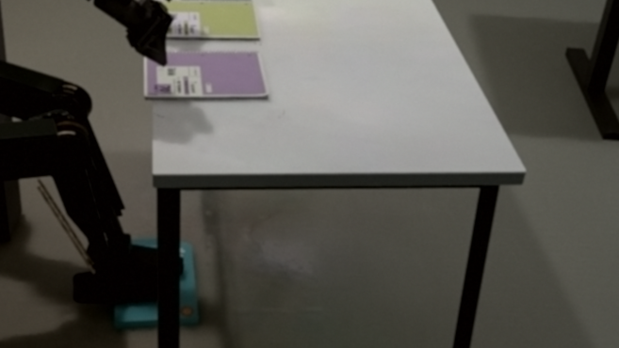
**Question:** From where this photo was taken, how far away is the purple notebook at 209,78, in m? Roughly is fine. Reply in plain English.
**Answer:** The purple notebook at 209,78 sits 2.1 meters from the camera.

**Question:** Give the 3D distance separating the green notebook at 210,20 and the purple notebook at 209,78. (Unit: m) Roughly is fine. Reply in plain English.
**Answer:** The actual distance between the green notebook at 210,20 and the purple notebook at 209,78 is close to 0.3 meters.

**Question:** Checking: how far is the green notebook at 210,20 from my camera right now, in m? Roughly is fine. Reply in plain English.
**Answer:** Relative to the camera, the green notebook at 210,20 sits at a depth of 2.3 meters.

